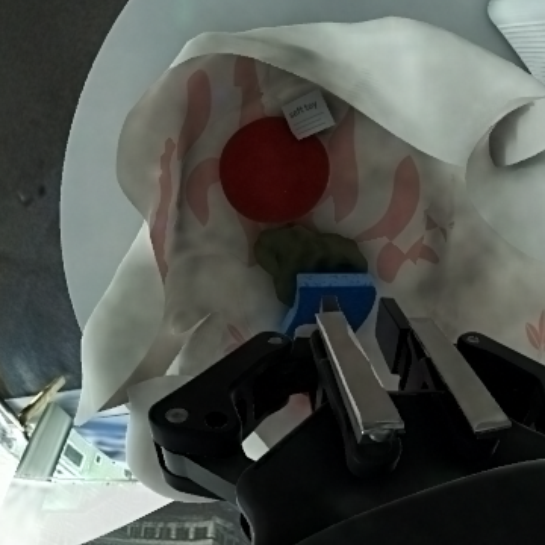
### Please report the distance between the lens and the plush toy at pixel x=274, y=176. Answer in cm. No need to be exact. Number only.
20

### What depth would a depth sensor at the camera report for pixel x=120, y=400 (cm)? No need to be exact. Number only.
18

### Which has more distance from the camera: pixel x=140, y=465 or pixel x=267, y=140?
pixel x=267, y=140

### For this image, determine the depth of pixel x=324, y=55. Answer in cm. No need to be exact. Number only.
15

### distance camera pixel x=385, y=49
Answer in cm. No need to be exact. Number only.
13

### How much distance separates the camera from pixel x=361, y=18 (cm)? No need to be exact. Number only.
21

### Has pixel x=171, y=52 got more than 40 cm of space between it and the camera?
No

